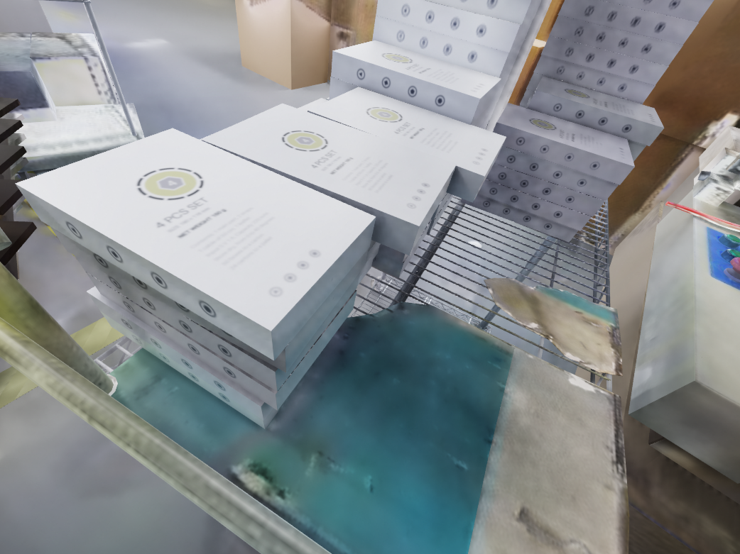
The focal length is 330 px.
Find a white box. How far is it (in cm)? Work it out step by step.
Location: (457, 145)
Opposite edges: (319, 104), (490, 170)
Apparent size = sqrt((490 - 319)^2 + (170 - 104)^2) = 183 px
Real size ≈ 19.3 cm
Distance from the camera = focal length * real size / apparent size = 330 * 19.3 / 183 = 34.8 cm
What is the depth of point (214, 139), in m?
0.270
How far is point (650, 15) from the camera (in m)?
0.504
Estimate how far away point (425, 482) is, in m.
0.274
